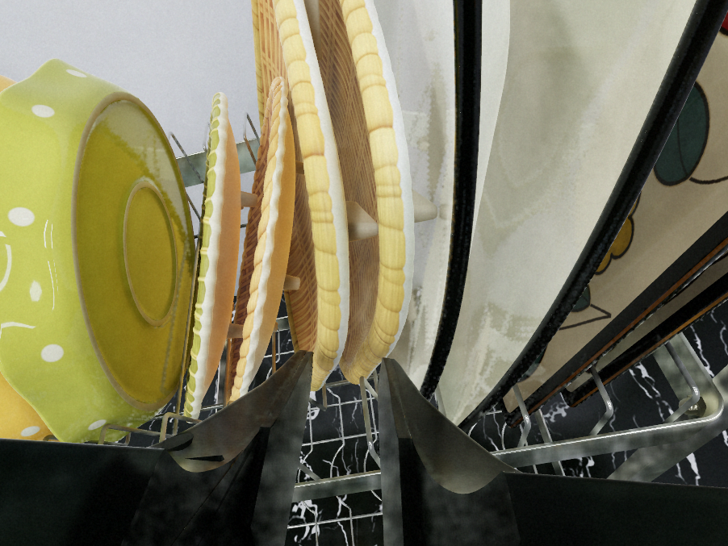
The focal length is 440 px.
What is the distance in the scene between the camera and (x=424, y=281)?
0.18 meters

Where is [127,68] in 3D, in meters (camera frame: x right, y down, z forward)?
(-0.230, -0.199, 0.423)

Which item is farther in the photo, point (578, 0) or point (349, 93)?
point (349, 93)

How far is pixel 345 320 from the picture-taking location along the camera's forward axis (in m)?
0.13

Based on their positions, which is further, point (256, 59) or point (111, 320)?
point (256, 59)

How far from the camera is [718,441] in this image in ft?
1.62

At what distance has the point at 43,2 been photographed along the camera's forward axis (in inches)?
14.72

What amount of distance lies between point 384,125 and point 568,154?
49 mm

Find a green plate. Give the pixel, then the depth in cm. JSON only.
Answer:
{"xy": [61, 277], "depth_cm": 15.7}

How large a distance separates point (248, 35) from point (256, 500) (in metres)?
0.42

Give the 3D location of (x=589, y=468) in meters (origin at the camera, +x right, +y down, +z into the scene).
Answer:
(0.249, 0.216, 0.499)

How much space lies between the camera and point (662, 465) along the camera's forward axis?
26.0 cm

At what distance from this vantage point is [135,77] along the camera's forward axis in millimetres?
430

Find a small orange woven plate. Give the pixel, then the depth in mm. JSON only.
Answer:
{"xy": [268, 179], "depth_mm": 165}

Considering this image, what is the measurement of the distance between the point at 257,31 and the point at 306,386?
206 millimetres

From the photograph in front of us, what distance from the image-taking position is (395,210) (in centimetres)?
11.4

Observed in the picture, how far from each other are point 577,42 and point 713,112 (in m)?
0.04

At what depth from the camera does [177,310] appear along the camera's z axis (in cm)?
28.3

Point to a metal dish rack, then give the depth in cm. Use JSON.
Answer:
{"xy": [654, 444], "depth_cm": 19.6}

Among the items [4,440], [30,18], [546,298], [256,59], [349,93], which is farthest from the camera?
[30,18]
